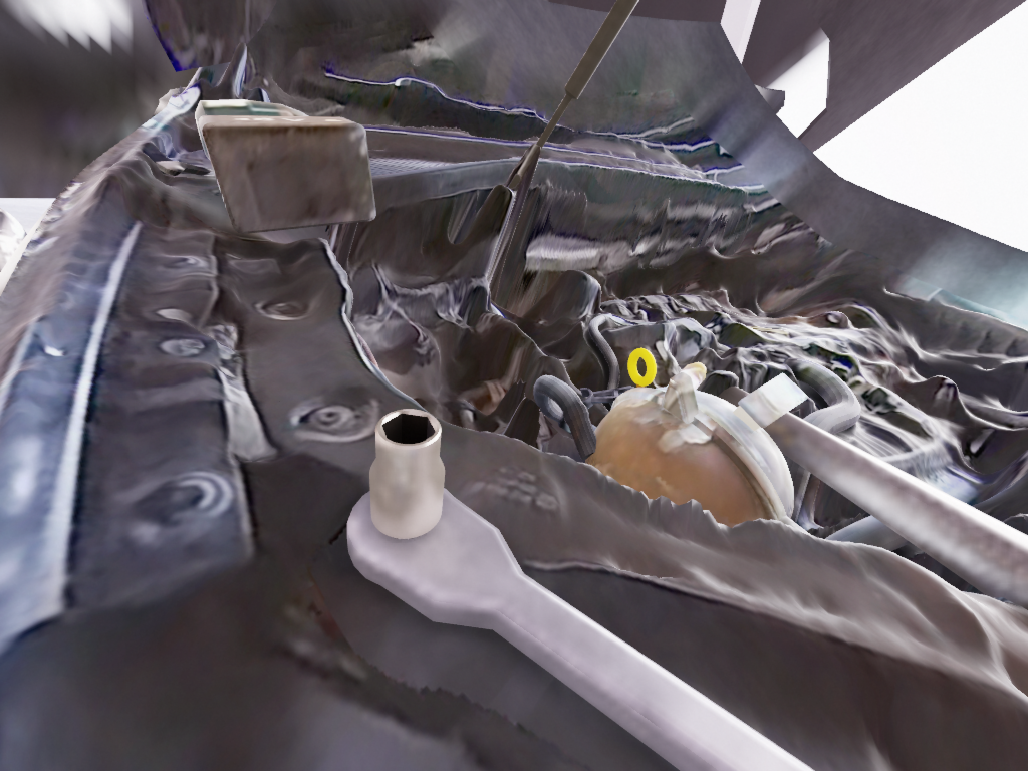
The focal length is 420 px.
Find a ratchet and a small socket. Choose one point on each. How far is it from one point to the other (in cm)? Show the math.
Ratchet: pixel (461, 577), depth ~ 12.2 cm
Small socket: pixel (416, 493), depth ~ 11.9 cm
Offset across the image ~ 2.8 cm
Depth offset = 12.2 - 11.9 = 0.3 cm
Straight-line distance = sqrt(offset across the image**2 + depth offset**2) = sqrt(2.8**2 + 0.3**2) = 2.8 cm
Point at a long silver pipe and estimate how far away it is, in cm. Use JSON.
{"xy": [973, 534], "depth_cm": 20.1}
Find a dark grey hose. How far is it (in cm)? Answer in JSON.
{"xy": [571, 418], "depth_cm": 33.7}
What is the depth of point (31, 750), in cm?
8.9
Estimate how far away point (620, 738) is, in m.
0.108
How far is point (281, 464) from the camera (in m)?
0.156
